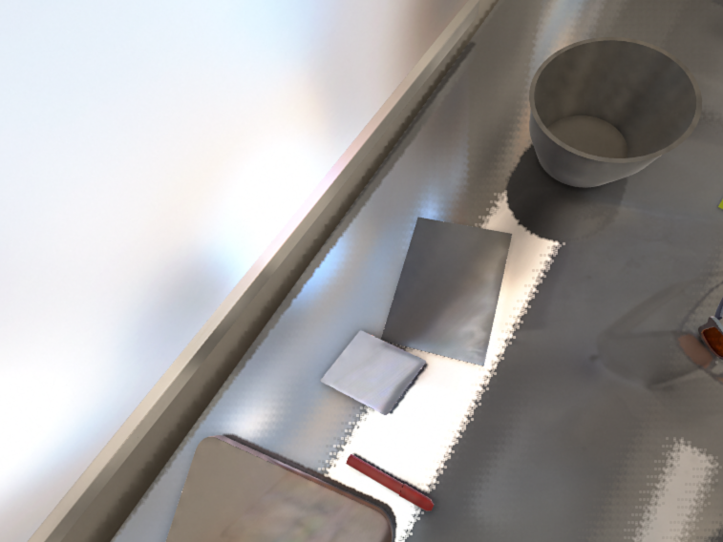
1. Give your best guess for how wide the grey rectangular sheet @ (449, 292) is.
[1] 293 millimeters
[2] 160 millimeters
2
2. Looking at this photo, is the grey round container @ (609, 105) or the sunglasses @ (714, 342) farther from where the picture was taken?
[1] the grey round container
[2] the sunglasses
1
3. Checking: how far is the red marker pen @ (390, 483) from my camera right now?
[1] 466 millimeters
[2] 222 millimeters
1
